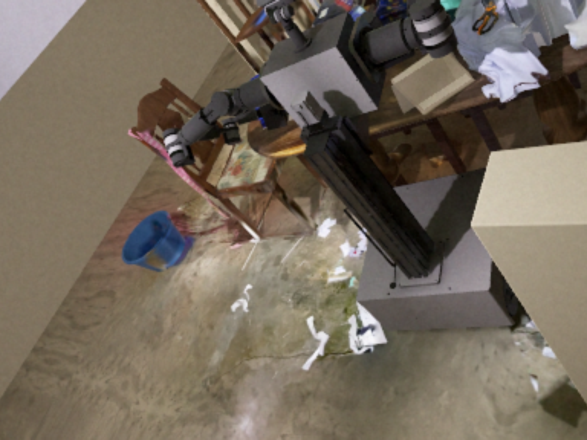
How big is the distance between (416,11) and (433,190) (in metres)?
0.98

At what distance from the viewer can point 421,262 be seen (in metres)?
1.97

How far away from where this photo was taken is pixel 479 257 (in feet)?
6.34

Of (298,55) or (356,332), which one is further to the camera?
(356,332)

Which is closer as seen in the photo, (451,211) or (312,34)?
(312,34)

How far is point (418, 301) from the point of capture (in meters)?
2.03

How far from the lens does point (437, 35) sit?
1.45 m

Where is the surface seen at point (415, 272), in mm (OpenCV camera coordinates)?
(451, 196, 1995)

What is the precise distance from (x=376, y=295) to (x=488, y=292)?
0.44m

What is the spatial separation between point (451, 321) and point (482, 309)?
170 mm

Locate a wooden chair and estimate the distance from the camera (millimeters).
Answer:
(260, 174), 2812 millimeters

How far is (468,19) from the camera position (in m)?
1.85

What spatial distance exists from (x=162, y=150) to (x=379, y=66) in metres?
1.57

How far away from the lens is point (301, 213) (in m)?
2.99

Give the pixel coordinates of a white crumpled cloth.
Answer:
(586, 29)

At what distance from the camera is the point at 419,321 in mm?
2158

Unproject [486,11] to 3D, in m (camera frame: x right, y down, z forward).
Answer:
(0.648, -0.700, 1.795)

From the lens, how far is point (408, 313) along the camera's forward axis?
83.76 inches

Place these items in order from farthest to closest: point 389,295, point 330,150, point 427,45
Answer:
point 389,295 → point 330,150 → point 427,45
